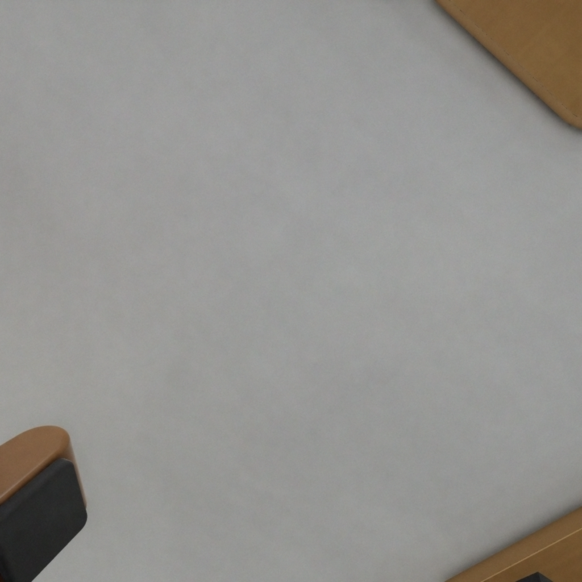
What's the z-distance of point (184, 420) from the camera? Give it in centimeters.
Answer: 14.3 centimeters
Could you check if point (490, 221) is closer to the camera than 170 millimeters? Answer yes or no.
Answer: Yes
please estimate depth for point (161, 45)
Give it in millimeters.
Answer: 129 millimeters
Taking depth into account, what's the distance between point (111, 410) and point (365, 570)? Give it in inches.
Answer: 3.6 inches
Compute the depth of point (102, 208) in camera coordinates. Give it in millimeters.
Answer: 142 millimeters
